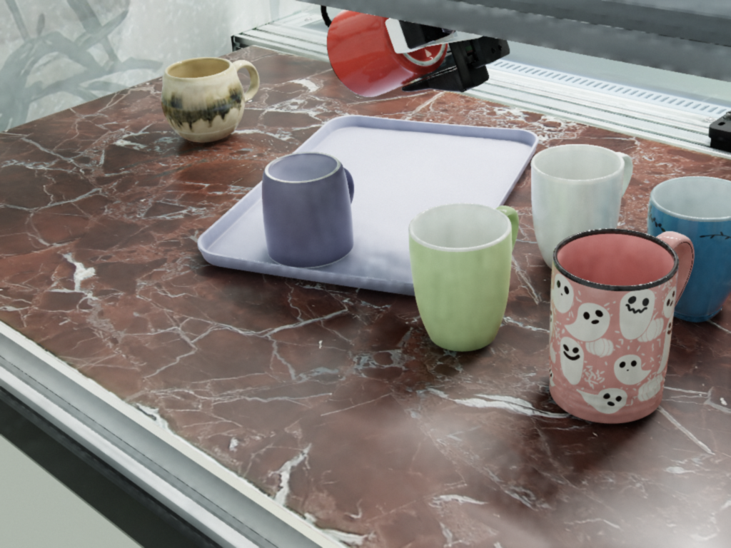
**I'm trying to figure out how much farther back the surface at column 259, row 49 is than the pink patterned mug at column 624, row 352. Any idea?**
90.0 cm

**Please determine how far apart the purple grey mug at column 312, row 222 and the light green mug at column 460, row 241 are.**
15.8 cm

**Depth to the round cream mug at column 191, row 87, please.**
120.8 cm

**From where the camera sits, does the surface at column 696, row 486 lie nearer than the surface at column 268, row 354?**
yes

